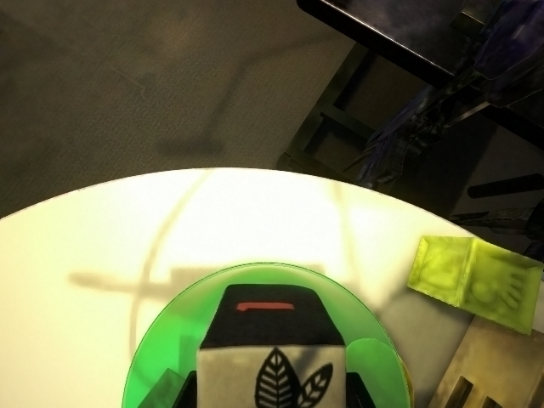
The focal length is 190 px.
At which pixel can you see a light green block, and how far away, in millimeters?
(492, 280), 141 millimeters

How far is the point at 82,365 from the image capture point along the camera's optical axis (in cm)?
17.9

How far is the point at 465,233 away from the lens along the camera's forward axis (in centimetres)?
19.7

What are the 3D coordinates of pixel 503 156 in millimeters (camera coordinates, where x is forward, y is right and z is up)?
(989, 1191, 243)

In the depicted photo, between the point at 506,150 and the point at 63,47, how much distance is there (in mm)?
2391

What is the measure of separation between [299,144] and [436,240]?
76.7cm

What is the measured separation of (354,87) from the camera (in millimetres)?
1022

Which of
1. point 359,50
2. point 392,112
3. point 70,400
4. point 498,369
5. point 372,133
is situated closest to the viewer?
point 498,369

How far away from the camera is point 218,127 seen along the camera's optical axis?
98.7 centimetres

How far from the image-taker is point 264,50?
3.414ft

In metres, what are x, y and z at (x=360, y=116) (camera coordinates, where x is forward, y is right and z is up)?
(1.005, 0.464, 0.459)

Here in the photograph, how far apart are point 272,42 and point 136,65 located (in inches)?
29.00

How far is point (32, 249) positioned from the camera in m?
0.191

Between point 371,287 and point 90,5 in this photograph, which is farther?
point 90,5

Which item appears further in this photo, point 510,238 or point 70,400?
point 510,238

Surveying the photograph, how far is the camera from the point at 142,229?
194 millimetres

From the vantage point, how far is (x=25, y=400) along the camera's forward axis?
0.175 meters

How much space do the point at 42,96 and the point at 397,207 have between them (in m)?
1.637
